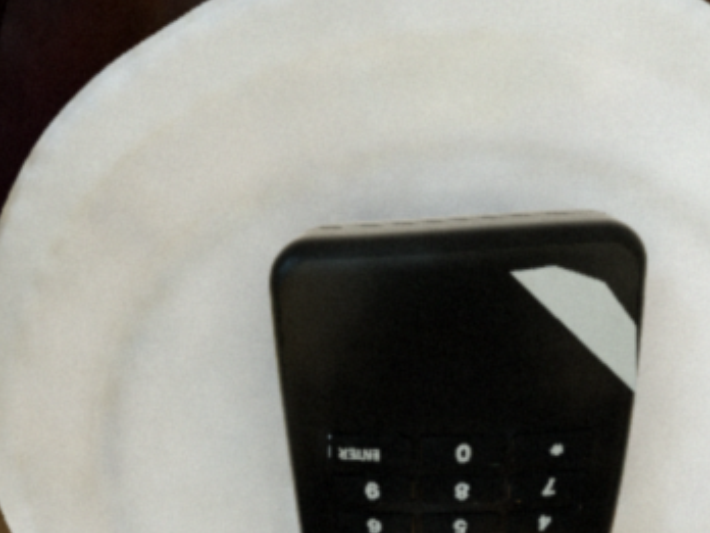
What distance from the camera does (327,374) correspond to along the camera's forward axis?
72 mm

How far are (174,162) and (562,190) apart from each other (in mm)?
75

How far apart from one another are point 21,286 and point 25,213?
0.02m

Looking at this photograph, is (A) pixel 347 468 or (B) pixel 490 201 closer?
(A) pixel 347 468

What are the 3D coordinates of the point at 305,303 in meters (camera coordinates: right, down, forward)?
(-0.007, 0.005, 0.071)

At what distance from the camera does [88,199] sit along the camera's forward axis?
8.9 cm

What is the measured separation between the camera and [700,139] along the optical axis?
77mm

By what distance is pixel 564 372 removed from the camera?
6.8cm

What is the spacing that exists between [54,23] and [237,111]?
74 millimetres

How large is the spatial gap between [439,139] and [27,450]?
12.4 centimetres

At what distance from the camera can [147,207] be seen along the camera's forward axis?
95 millimetres

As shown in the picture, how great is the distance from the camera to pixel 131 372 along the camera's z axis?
0.12 meters

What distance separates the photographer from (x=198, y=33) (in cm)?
7.8

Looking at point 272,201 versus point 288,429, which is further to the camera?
point 272,201

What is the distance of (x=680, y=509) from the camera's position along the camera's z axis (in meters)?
0.10

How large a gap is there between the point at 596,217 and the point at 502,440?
3.6 cm

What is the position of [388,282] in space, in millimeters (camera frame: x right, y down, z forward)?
(5, 2, 69)

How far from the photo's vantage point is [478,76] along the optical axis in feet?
0.27

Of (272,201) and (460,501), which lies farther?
(272,201)

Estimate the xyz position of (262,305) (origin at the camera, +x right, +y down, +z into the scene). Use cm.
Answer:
(-2.0, 0.8, 10.7)
